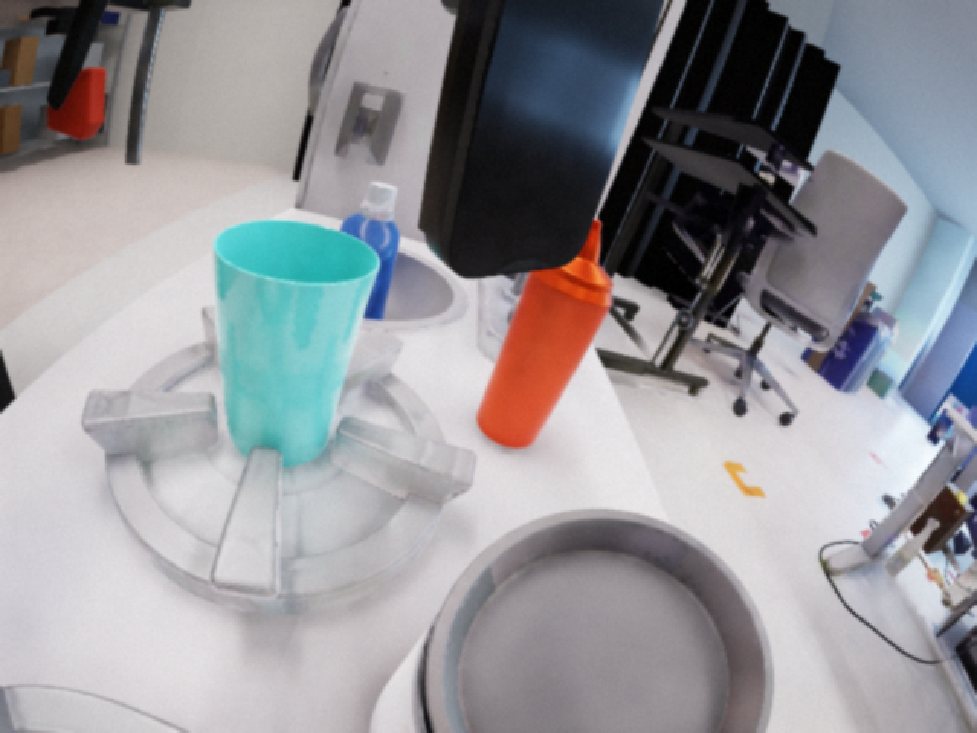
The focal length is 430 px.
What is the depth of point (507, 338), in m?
0.178
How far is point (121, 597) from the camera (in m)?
0.076
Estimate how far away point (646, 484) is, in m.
0.205
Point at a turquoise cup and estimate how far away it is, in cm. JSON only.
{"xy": [295, 293], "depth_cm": 9.1}
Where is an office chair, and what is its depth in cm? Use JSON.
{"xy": [805, 300], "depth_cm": 128.6}
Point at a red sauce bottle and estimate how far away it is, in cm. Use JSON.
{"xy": [525, 388], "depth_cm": 17.6}
